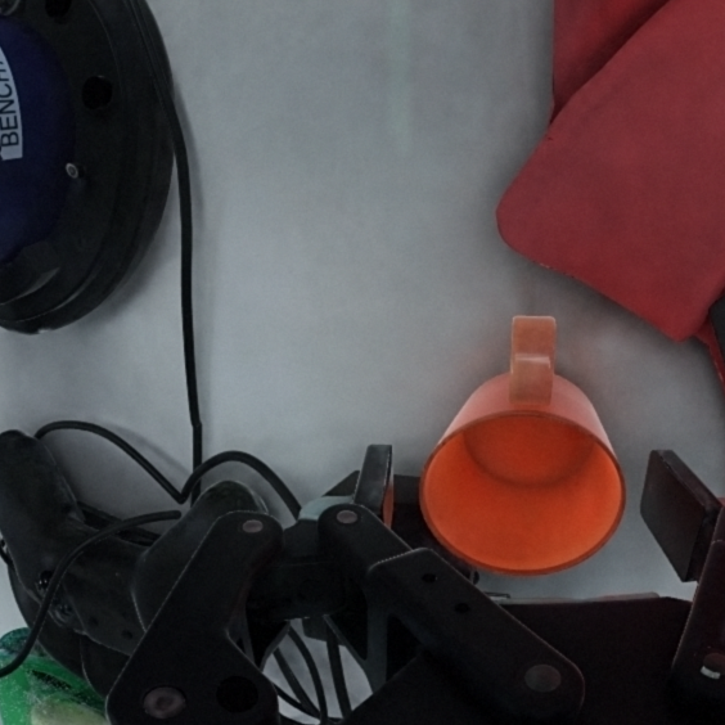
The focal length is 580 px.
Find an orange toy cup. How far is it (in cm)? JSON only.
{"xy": [519, 504], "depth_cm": 19.2}
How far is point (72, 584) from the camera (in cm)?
22.3
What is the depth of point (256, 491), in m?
0.229
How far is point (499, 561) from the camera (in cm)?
17.0
